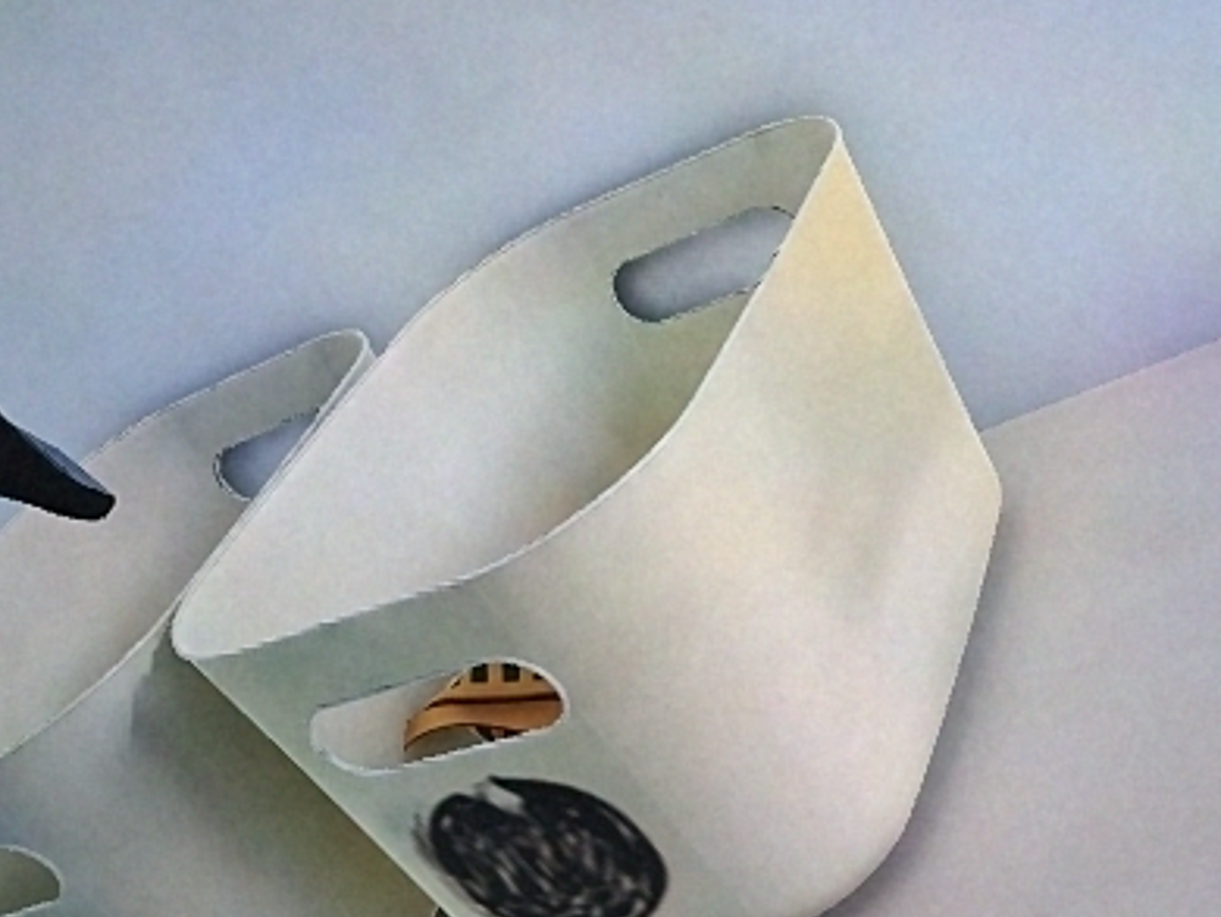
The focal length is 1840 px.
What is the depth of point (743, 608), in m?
0.46
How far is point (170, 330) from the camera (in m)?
0.72
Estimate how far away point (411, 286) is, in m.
0.69
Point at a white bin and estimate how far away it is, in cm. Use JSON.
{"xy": [752, 661], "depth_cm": 45.9}
